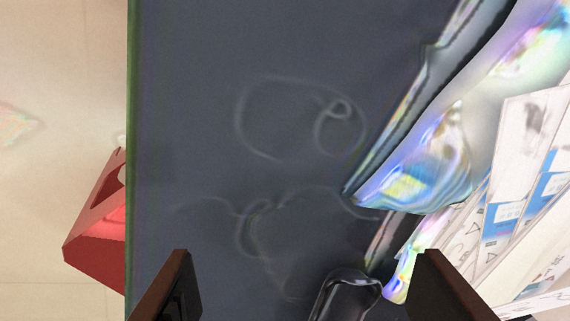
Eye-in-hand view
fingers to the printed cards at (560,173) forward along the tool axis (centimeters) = 9
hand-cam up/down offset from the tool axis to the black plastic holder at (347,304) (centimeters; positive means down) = 16
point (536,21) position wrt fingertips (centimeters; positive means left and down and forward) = [-13, -9, 10]
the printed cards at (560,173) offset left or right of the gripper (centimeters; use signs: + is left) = -18
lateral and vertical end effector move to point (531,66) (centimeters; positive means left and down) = [-14, -6]
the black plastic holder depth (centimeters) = 26
